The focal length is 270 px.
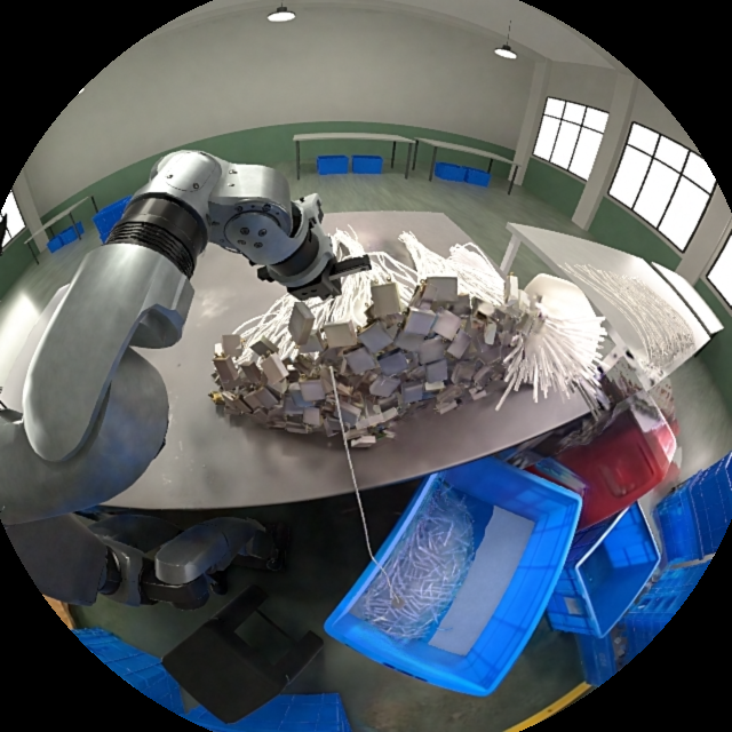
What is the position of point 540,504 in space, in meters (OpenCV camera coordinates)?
(0.476, 0.379, 0.572)

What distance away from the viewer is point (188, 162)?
102mm

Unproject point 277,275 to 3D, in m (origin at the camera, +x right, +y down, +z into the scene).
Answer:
(-0.079, -0.082, 0.227)

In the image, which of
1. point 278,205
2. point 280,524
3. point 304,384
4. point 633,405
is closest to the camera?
point 278,205

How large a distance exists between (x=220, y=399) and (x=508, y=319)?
0.474m

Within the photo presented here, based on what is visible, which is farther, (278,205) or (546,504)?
(546,504)

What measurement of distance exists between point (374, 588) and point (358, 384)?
1.848 ft

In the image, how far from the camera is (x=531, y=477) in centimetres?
53.9

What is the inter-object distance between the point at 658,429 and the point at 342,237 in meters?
1.322

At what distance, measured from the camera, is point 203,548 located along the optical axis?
355 millimetres

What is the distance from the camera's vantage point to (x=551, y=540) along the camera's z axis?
48.2 cm

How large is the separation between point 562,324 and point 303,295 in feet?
1.171

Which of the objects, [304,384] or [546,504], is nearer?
[304,384]

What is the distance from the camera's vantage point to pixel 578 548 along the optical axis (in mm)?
721

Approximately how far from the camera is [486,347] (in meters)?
0.361

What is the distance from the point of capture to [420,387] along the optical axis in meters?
0.347

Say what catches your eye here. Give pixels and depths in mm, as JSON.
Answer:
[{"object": "plastic seat", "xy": [222, 635], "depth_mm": 376}, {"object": "blue plastic crate", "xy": [419, 660], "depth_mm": 338}, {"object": "wired component", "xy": [302, 317], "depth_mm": 225}]

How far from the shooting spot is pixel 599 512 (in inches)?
26.91
